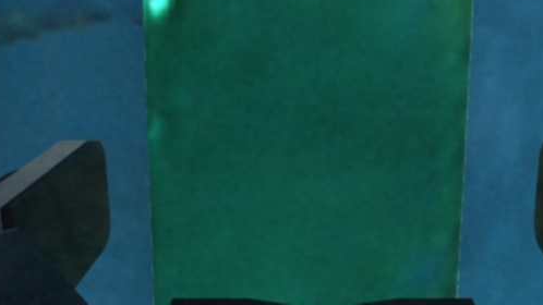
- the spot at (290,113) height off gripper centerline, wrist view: Up by 1.1 centimetres.
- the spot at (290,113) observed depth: 14.1 centimetres.
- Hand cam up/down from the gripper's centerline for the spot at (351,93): Up.
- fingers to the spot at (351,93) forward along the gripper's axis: 1.3 centimetres.
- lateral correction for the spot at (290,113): Left by 0.7 centimetres.
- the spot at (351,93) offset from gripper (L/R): Right by 0.7 centimetres.
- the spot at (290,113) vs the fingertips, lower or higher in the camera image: Higher.
